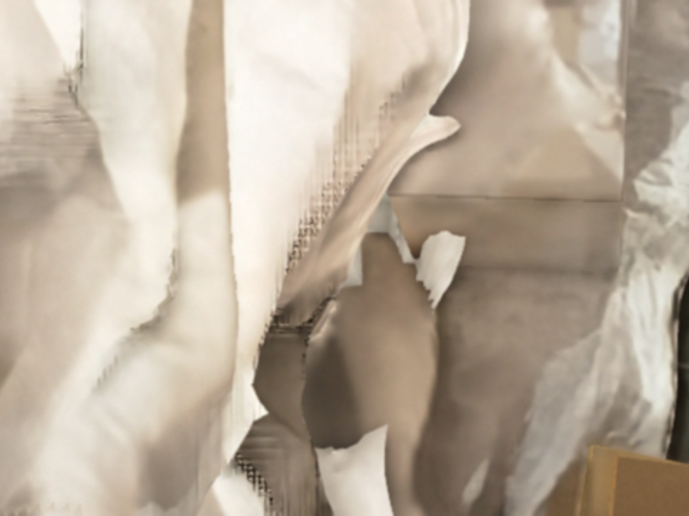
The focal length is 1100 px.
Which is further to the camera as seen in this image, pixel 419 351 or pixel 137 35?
pixel 419 351

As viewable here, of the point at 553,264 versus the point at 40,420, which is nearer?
the point at 40,420

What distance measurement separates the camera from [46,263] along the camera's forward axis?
581 millimetres

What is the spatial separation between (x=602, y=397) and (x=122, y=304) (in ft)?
0.945

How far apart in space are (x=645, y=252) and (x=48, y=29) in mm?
373

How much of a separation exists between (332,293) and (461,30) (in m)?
0.160

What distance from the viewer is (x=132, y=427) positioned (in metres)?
0.559

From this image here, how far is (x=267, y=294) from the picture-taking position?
525 mm

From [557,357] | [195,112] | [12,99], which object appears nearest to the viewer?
[12,99]

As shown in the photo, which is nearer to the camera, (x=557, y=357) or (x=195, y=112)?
(x=195, y=112)

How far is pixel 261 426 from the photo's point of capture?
0.602 m

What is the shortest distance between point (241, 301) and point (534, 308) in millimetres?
221

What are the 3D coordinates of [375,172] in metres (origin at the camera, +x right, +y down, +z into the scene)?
(0.017, -0.047, 0.603)

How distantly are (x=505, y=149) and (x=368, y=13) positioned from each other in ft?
0.344

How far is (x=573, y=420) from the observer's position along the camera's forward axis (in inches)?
25.57

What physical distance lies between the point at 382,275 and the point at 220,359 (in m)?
0.183

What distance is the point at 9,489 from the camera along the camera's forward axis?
0.552m

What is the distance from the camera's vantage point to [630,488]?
598mm

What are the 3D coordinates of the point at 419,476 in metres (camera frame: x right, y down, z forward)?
(0.044, 0.127, 0.637)

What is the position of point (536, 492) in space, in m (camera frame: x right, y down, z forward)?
(0.113, 0.138, 0.645)

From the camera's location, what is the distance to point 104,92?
0.534 m

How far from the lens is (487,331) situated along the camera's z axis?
2.194 feet

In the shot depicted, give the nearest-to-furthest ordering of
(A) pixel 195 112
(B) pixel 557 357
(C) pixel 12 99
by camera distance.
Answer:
(C) pixel 12 99 < (A) pixel 195 112 < (B) pixel 557 357
